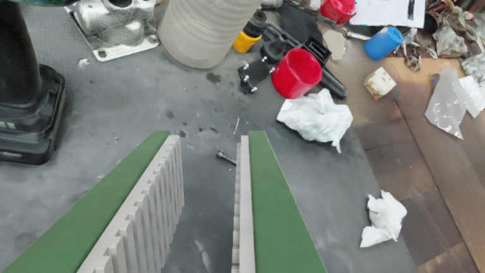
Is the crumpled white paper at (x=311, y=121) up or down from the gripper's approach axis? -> Down
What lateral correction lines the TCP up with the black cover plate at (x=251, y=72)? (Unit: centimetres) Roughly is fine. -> 2 centimetres to the right
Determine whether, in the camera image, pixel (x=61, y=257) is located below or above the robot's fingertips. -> Below
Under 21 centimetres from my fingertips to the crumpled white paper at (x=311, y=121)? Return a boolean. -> False
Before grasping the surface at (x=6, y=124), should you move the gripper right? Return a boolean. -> False
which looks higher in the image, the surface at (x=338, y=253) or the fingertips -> The fingertips
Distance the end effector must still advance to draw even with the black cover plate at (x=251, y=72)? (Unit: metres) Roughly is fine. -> 0.32 metres
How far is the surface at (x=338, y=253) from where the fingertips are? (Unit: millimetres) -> 308 millimetres
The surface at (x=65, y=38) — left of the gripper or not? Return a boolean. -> True
